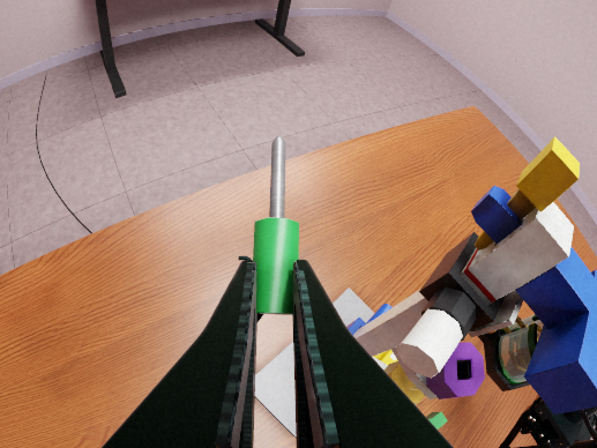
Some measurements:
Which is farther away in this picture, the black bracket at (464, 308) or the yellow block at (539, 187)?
The black bracket lies farther out.
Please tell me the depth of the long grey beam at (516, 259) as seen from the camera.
Looks like 5.0 inches.
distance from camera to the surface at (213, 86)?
The depth is 71.2 inches.
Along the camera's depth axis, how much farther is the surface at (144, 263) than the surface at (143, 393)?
That's about 3.5 inches.
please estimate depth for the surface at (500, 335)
Depth: 6.8 inches.
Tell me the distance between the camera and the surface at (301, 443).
The depth is 2.9 inches.
